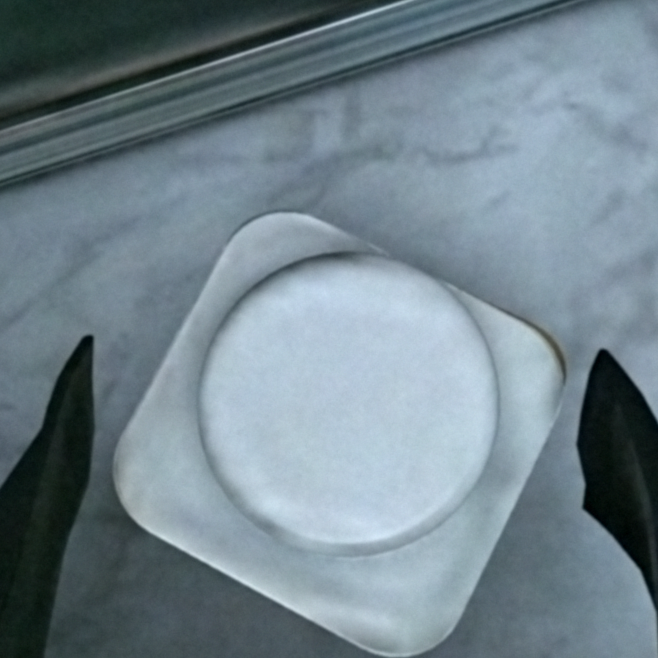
1. the depth at the point at (534, 494), in centimetres? No need to be exact. Leave out the unit.
34
2. Depth estimate for the point at (0, 50), please. (Unit: centimetres) No need to be exact. Leave out the unit.
27
3. How much distance separates the camera from the point at (328, 618), in centimetres? No need to be exact. Leave out the unit.
17
4. When you look at this photo, can you tell me which of the two, the point at (1, 434) or the point at (94, 16), is positioned farther away from the camera that took it?
point at (1, 434)
5. Estimate the camera's range to the point at (142, 81). (Unit: centimetres) No need to be exact. Leave out the unit.
30
6. The point at (406, 283) closer than 10 cm to the lens?
no
